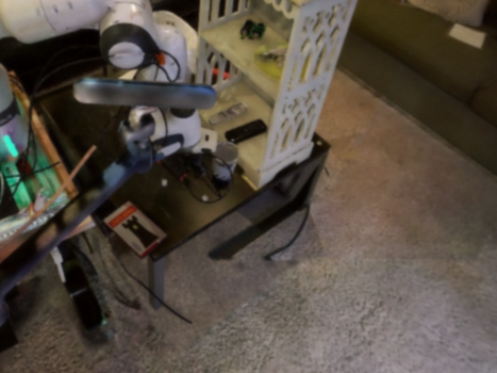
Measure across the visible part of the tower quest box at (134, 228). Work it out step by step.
True span ≈ 10.5 cm
Edges: (123, 241), (146, 216)
Span in the image = √((146 − 123)² + (241 − 216)²) = 34 px
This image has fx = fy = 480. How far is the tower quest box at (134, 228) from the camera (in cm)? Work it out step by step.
Depth = focal length × true span / span in the image = 480 × 10.5 / 34 = 148.2 cm
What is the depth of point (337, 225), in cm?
202.9
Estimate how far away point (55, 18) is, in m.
0.91
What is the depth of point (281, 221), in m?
2.01
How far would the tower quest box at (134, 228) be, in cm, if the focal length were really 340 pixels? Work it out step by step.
Depth = focal length × true span / span in the image = 340 × 10.5 / 34 = 105.0 cm
